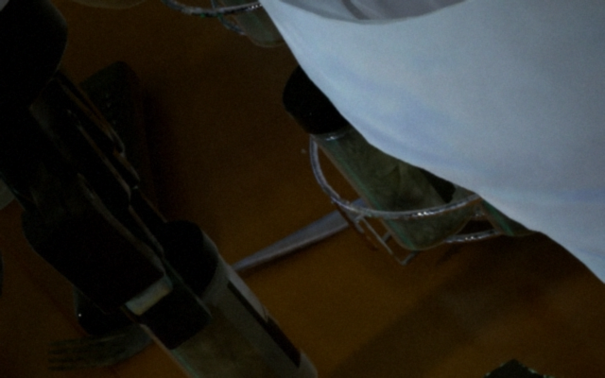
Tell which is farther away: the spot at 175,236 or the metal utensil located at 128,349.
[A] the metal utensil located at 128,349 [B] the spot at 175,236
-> [A] the metal utensil located at 128,349
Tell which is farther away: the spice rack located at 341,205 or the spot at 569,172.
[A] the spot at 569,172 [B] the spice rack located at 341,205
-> [B] the spice rack located at 341,205
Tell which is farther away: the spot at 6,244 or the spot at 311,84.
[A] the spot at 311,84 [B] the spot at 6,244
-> [B] the spot at 6,244
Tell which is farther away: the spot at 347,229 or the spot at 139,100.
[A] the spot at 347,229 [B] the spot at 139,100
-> [B] the spot at 139,100
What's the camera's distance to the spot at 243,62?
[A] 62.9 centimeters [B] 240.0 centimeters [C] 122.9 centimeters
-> [C] 122.9 centimeters
